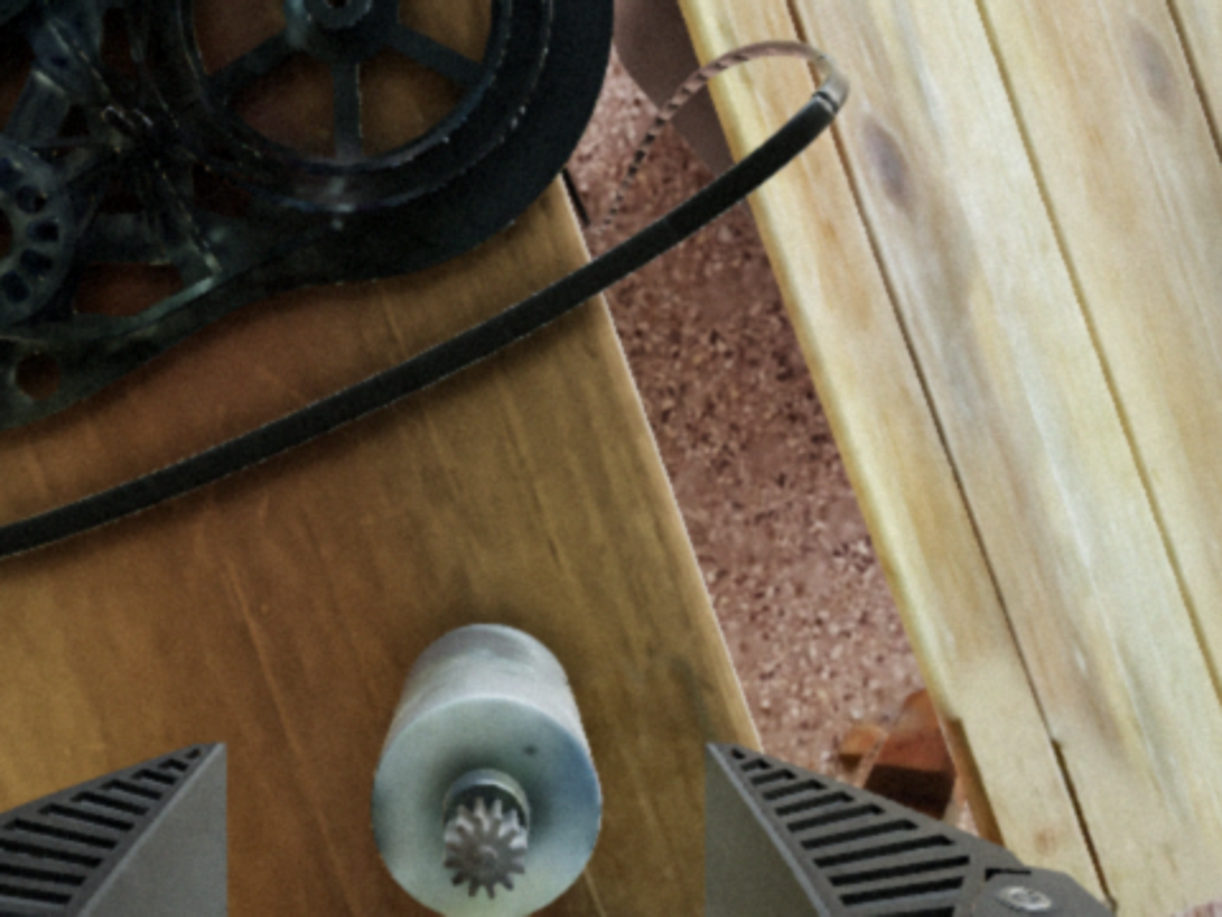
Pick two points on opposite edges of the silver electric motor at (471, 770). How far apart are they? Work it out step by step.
Actual size ≈ 3.4 cm
Edges: (374, 770), (595, 770)
Apparent size = 595 − 374 = 221 px
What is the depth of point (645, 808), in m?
0.220
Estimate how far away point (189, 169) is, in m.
0.213
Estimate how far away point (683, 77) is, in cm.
77.2
